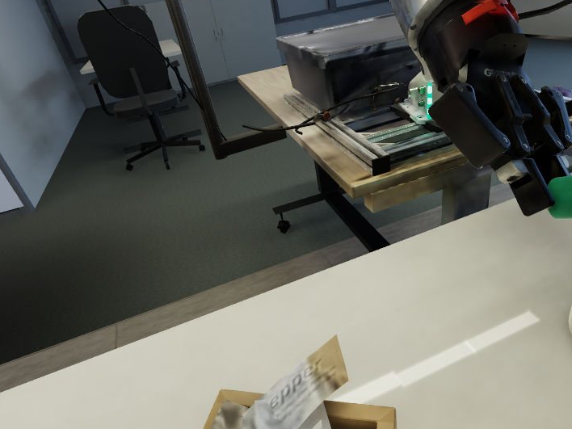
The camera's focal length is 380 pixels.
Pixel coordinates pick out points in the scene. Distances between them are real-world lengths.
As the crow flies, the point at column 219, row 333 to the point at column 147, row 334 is 139.8 cm.
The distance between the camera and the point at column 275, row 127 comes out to 116.9 cm.
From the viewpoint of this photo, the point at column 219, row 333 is 31.9 cm away.
